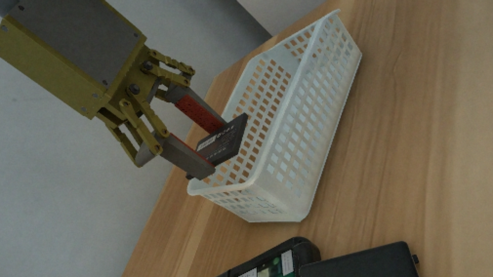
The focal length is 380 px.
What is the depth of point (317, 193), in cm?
40.1
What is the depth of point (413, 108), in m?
0.363
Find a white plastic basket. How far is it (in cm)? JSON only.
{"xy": [316, 93], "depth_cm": 41.6}
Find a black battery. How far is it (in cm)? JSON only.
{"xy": [223, 151], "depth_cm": 35.8}
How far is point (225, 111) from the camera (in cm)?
49.0
